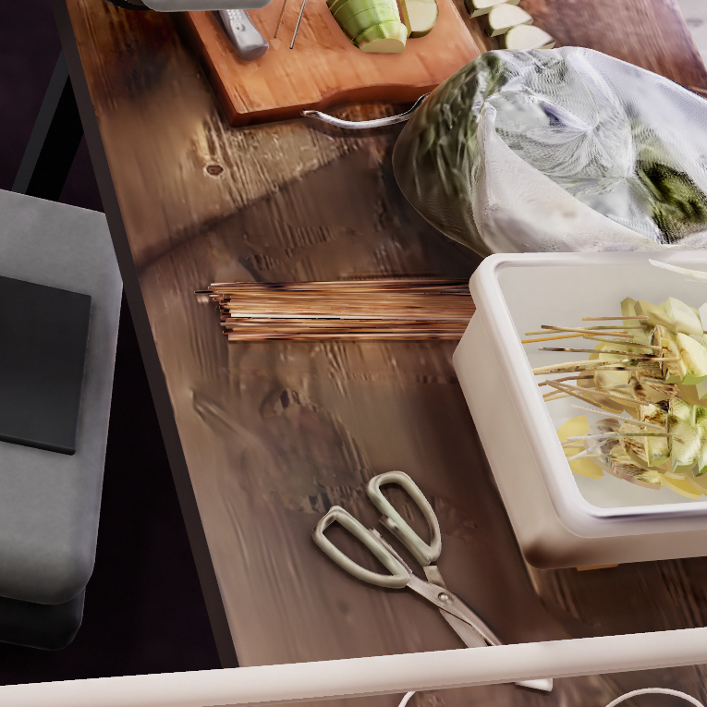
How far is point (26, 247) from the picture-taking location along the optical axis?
258.2cm

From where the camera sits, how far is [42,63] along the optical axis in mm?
2991

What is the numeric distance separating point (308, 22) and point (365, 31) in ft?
0.166

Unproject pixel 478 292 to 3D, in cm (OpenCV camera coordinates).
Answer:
(9.5, -4.6, 186.6)

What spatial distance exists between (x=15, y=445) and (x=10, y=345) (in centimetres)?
11.6

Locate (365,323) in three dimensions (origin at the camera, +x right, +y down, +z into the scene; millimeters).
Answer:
(10, -24, 1953)

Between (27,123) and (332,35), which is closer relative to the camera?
(332,35)

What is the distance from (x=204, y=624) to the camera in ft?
8.592

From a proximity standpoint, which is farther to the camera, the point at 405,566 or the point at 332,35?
the point at 332,35

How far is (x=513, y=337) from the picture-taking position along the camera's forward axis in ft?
6.019

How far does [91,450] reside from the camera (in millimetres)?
2471

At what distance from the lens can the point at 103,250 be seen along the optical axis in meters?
2.615

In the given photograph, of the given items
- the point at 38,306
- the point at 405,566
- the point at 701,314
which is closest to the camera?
the point at 405,566

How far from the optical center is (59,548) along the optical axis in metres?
2.390

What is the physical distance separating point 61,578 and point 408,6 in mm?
667

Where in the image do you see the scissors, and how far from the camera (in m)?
(472,635), 1.823 m

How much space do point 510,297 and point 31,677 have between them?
84.1 centimetres

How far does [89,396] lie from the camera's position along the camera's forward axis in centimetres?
250.3
